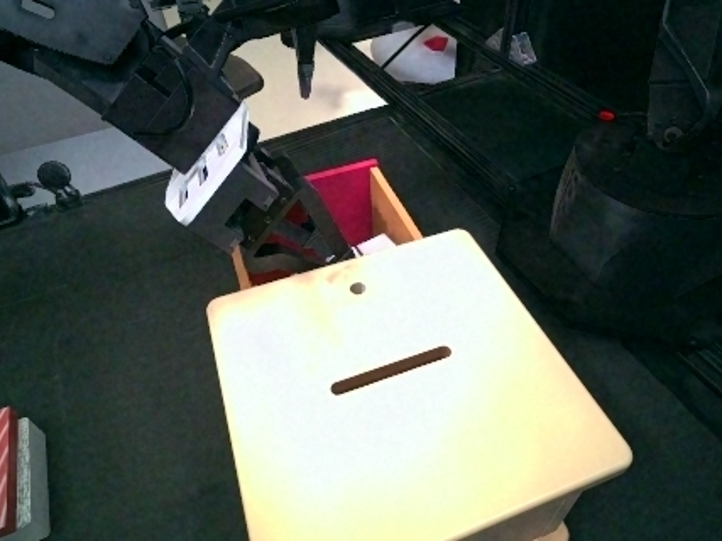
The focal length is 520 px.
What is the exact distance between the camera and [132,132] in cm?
25.5

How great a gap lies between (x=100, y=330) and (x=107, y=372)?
0.042 m

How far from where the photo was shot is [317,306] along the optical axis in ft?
0.867

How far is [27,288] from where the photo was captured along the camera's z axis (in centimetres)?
43.8

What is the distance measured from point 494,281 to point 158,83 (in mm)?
192

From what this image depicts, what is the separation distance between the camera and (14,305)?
1.396 feet

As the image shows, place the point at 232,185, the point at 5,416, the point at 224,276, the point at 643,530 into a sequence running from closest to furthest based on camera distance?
the point at 232,185 < the point at 643,530 < the point at 5,416 < the point at 224,276

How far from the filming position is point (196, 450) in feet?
1.091

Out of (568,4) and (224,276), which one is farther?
(568,4)

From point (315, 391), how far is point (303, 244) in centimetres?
13.6

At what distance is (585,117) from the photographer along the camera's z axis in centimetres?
56.6

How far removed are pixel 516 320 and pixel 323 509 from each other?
0.124 m

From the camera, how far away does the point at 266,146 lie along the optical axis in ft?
1.860

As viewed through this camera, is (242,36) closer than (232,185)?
No

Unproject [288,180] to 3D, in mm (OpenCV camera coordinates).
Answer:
(-45, -57, 328)

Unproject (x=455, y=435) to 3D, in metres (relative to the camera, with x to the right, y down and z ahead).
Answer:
(0.039, 0.068, 0.214)

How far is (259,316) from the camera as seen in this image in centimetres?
26.2
